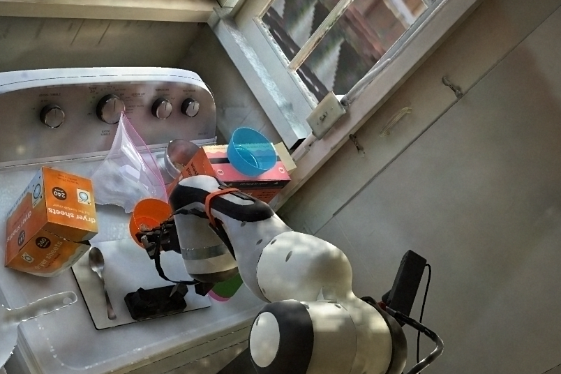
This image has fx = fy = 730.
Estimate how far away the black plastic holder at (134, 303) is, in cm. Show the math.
True span ≈ 13.1 cm
Edge pixels: (127, 306), (186, 294)
Apparent span = sqrt((186 - 127)^2 + (306 - 294)^2) = 60 px
Depth = focal length * true span / apparent span = 730 * 13.1 / 60 = 159.4 cm
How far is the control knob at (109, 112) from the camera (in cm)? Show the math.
True span ≈ 6.5 cm
Edge pixels: (104, 122), (117, 97)
Apparent span = sqrt((117 - 104)^2 + (122 - 97)^2) = 28 px
Depth = focal length * true span / apparent span = 730 * 6.5 / 28 = 169.5 cm
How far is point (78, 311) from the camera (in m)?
1.497
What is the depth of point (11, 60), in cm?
181.1
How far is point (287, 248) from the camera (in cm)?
98.9
